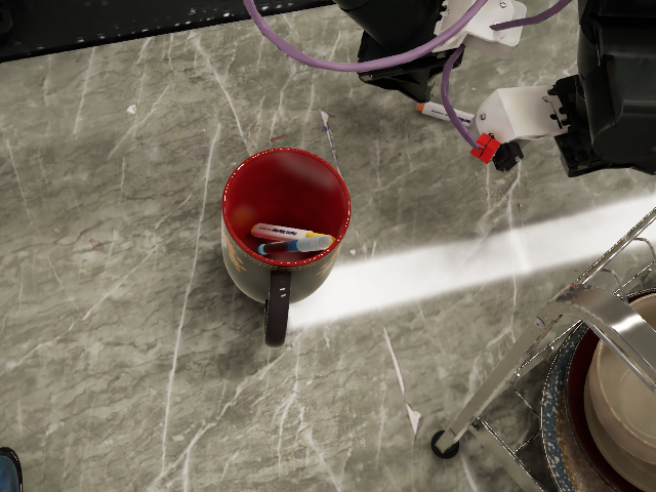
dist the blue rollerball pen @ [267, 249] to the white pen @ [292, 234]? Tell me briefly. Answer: They're about 0.04 metres apart.
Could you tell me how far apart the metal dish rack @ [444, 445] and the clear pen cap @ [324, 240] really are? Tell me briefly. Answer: Around 0.21 metres.
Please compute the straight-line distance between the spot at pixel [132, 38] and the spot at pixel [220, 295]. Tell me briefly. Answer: Just about 0.28 metres.
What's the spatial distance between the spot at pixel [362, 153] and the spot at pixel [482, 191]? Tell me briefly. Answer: It comes to 0.12 metres.
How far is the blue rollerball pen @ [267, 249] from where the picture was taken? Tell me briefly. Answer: It's about 1.24 metres away.
